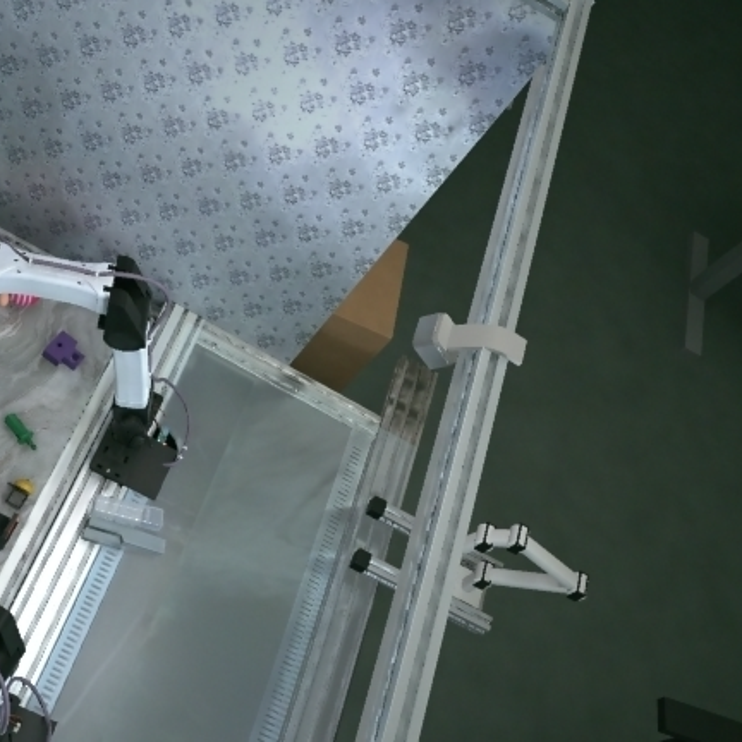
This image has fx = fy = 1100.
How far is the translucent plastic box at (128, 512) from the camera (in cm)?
192.5
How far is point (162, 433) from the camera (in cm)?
203.0
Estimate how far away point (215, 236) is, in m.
2.003
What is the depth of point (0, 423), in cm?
191.6
